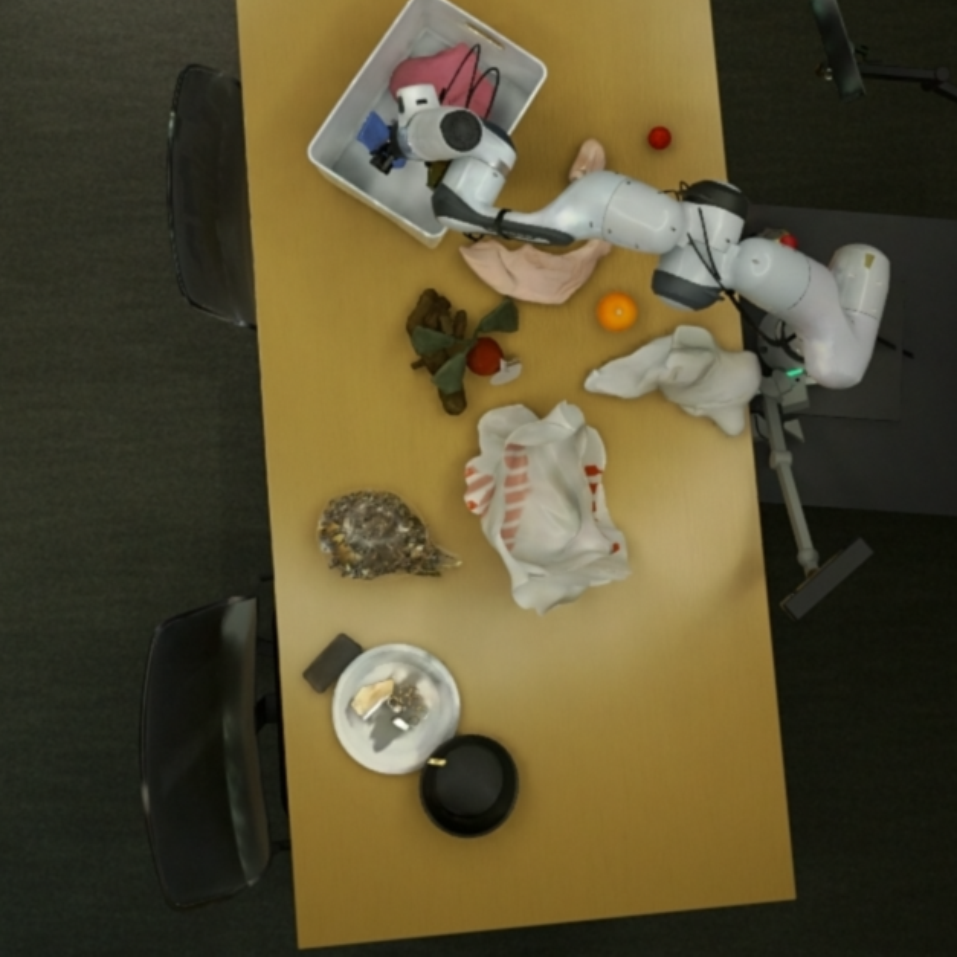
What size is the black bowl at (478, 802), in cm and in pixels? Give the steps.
True span ≈ 17.9 cm
Edge pixels: (469, 734), (469, 837)
Apparent span = 837 − 734 = 103 px
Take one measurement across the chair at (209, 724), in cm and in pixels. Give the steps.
True span ≈ 51.9 cm
Edge pixels: (202, 606), (221, 901)
Apparent span = √((221 − 202)² + (901 − 606)²) = 296 px
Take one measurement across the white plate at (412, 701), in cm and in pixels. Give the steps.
True span ≈ 22.6 cm
Edge pixels: (349, 752), (439, 662)
Apparent span = √((439 − 349)² + (752 − 662)²) = 127 px
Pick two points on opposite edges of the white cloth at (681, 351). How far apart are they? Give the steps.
True span ≈ 14.2 cm
Edge pixels: (667, 399), (690, 326)
Apparent span = √((690 − 667)² + (399 − 326)²) = 77 px
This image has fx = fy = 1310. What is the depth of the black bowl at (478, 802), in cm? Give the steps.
Depth = focal length × true span / apparent span = 1310 × 17.9 / 103 = 227.7 cm
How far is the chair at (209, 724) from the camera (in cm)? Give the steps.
Depth = focal length × true span / apparent span = 1310 × 51.9 / 296 = 229.7 cm
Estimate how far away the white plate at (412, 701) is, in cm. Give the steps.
Depth = focal length × true span / apparent span = 1310 × 22.6 / 127 = 233.1 cm
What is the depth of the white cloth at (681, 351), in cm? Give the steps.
Depth = focal length × true span / apparent span = 1310 × 14.2 / 77 = 241.6 cm
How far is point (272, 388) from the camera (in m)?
2.424
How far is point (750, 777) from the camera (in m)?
2.412
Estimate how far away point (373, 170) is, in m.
2.469
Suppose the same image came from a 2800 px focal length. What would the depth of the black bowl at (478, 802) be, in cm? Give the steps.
Depth = focal length × true span / apparent span = 2800 × 17.9 / 103 = 486.6 cm
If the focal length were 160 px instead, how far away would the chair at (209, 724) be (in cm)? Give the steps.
Depth = focal length × true span / apparent span = 160 × 51.9 / 296 = 28.1 cm
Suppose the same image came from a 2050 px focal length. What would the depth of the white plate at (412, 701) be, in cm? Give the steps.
Depth = focal length × true span / apparent span = 2050 × 22.6 / 127 = 364.8 cm
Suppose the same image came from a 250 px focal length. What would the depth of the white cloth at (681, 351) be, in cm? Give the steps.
Depth = focal length × true span / apparent span = 250 × 14.2 / 77 = 46.1 cm
